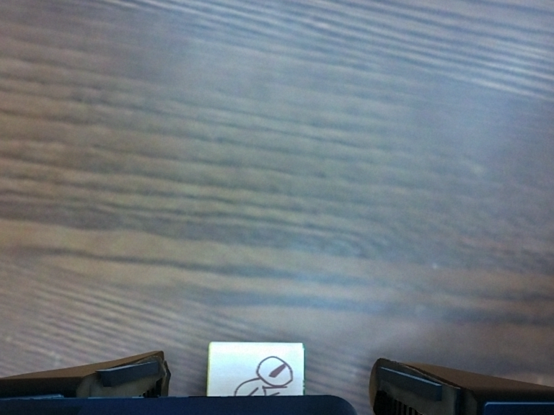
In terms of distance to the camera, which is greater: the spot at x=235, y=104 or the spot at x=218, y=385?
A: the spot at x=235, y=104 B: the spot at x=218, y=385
A
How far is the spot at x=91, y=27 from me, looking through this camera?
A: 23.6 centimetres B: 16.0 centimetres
A
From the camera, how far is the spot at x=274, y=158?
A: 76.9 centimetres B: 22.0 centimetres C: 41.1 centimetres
B
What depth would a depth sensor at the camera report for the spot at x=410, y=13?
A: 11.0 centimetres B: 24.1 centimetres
B
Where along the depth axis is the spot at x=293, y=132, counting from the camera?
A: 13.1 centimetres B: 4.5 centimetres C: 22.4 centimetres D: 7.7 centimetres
C
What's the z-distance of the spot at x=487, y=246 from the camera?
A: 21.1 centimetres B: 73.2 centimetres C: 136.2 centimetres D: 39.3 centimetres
A
